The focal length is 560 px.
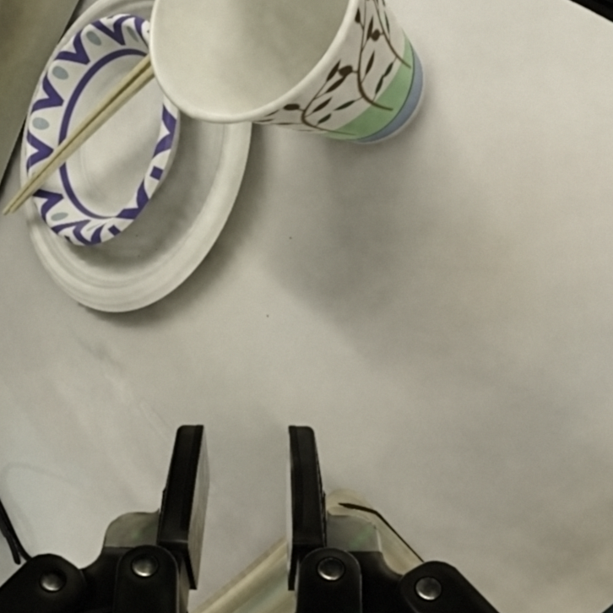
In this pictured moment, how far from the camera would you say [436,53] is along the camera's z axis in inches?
9.83

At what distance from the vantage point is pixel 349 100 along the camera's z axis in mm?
195

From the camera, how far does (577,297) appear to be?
0.746 feet

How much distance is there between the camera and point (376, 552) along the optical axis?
10.9 cm

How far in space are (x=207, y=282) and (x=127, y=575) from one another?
0.796ft

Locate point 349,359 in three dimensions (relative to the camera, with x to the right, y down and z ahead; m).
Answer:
(0.022, 0.027, 0.284)

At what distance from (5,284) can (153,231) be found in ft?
0.643

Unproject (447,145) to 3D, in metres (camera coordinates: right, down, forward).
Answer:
(0.068, -0.075, 0.252)

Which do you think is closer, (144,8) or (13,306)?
(144,8)

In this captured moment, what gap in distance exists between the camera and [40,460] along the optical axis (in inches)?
16.92

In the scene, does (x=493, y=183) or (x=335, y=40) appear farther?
(x=493, y=183)

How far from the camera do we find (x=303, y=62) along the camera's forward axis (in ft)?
0.869

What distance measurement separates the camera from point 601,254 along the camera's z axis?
0.221 meters

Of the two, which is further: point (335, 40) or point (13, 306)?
point (13, 306)

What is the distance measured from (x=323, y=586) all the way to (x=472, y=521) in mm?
186

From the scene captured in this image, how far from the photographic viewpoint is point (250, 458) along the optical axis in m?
0.318

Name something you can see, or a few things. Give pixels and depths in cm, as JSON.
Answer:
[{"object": "patterned paper cup", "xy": [345, 70], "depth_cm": 17.3}, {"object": "wooden chopsticks", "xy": [132, 90], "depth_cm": 28.7}]

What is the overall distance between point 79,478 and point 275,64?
0.338 metres
